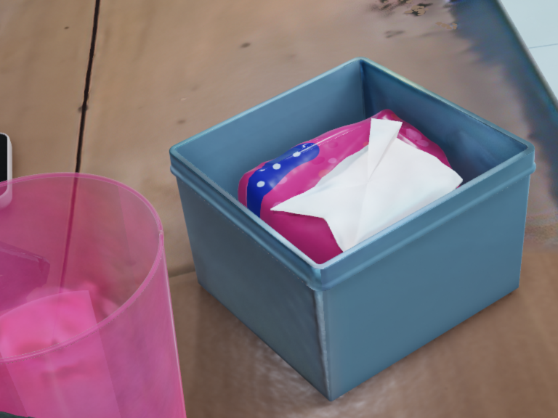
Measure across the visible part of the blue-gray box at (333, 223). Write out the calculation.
Real span ≈ 15.6 cm
Opposite edges: (213, 297), (496, 124)
Apparent span = √((496 − 213)² + (297 − 124)²) = 332 px
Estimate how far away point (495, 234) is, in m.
0.46
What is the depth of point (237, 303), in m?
0.49
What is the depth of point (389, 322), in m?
0.45
